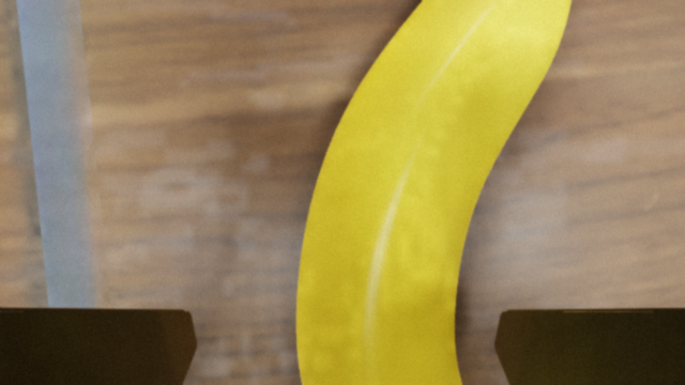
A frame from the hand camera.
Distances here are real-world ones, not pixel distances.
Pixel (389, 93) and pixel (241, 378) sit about 0.09 m from each other.
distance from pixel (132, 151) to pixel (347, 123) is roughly 0.07 m
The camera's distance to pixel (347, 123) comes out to 0.10 m.
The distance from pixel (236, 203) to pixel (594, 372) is 0.09 m.
